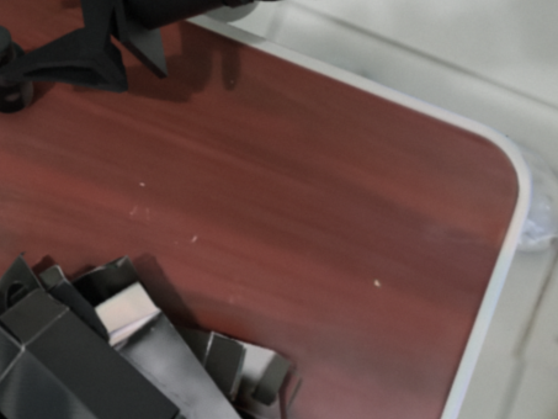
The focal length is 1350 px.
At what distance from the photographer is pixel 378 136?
3.290 feet

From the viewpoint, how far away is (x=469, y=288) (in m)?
0.97

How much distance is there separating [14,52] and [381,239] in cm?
28.9

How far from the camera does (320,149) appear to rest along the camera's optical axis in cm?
99.5

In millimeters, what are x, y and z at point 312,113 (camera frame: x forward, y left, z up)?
(1004, -25, 70)

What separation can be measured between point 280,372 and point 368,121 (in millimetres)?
205

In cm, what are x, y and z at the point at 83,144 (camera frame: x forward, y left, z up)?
(98.0, 14.1, 4.7)

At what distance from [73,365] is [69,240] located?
12.2cm

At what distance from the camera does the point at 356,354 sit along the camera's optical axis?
0.95 meters

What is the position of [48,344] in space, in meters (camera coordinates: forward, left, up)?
(0.865, 0.147, -0.086)

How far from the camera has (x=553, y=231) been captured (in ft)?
4.94

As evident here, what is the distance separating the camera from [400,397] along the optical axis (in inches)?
36.97

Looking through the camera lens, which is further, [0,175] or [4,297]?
[0,175]

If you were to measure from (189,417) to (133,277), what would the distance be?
102mm

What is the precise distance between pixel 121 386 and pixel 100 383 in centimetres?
1.3

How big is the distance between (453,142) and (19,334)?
353 mm

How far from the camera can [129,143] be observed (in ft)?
3.23

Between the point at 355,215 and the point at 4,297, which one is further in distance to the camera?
the point at 355,215

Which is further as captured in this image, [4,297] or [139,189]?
[139,189]

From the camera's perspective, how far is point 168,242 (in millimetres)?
961

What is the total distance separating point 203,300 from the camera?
950 mm
